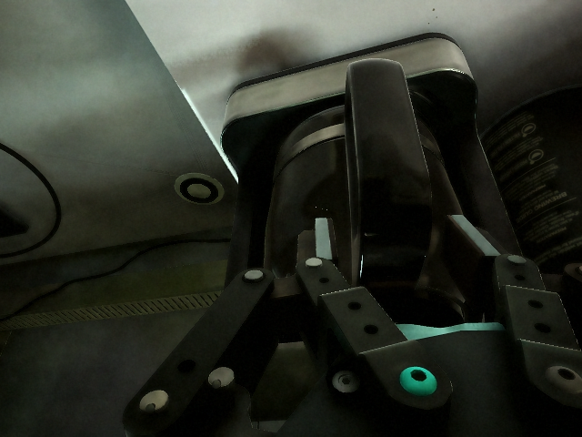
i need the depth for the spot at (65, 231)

76.0 centimeters

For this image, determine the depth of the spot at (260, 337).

11.9 centimeters

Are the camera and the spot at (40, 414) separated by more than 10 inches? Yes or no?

Yes

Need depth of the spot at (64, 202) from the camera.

68.8 centimeters

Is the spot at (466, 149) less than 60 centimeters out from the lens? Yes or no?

Yes

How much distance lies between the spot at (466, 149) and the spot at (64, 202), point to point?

65.2 centimeters

